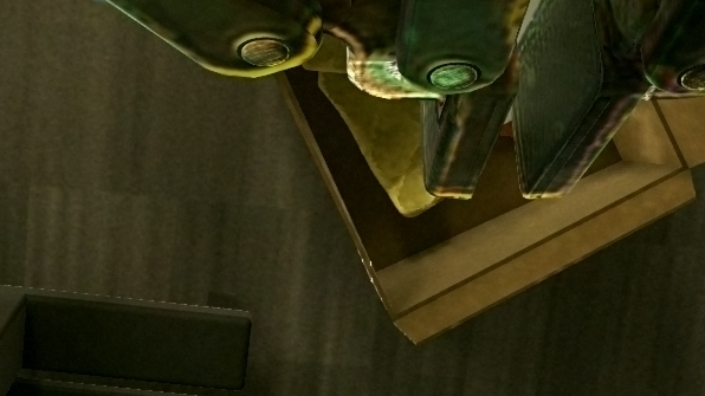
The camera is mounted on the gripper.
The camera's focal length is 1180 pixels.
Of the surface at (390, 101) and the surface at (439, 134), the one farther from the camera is the surface at (390, 101).
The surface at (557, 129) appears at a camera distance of 15 centimetres.
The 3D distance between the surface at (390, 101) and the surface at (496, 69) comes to 91 centimetres.
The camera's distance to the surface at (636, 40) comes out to 13 centimetres.
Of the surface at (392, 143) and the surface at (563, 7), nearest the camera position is the surface at (563, 7).
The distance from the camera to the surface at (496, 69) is 13 centimetres.
